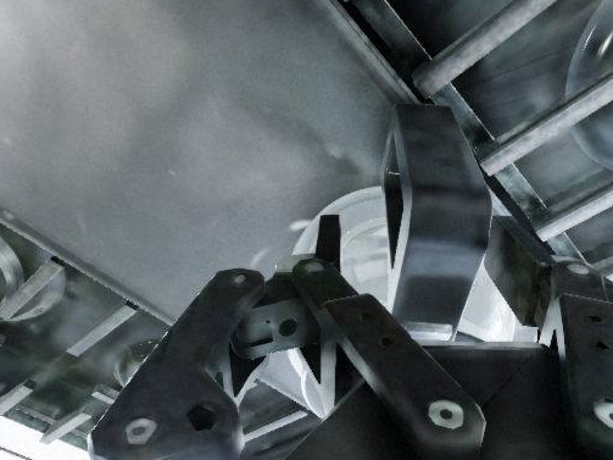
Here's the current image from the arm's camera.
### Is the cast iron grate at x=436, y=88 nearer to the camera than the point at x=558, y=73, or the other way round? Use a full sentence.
Checking the point at x=558, y=73 against the cast iron grate at x=436, y=88, the one with less depth is the cast iron grate at x=436, y=88.

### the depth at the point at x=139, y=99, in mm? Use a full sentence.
In camera coordinates, the point at x=139, y=99 has a depth of 224 millimetres.

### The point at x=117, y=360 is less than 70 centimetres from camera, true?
yes

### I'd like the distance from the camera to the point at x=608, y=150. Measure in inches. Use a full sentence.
The distance from the camera to the point at x=608, y=150 is 10.5 inches.

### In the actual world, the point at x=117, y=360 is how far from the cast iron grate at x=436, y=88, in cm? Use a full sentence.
The point at x=117, y=360 and the cast iron grate at x=436, y=88 sit about 39.7 centimetres from each other.

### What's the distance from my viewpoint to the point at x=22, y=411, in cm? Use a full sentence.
The point at x=22, y=411 appears at a camera distance of 45.8 centimetres.

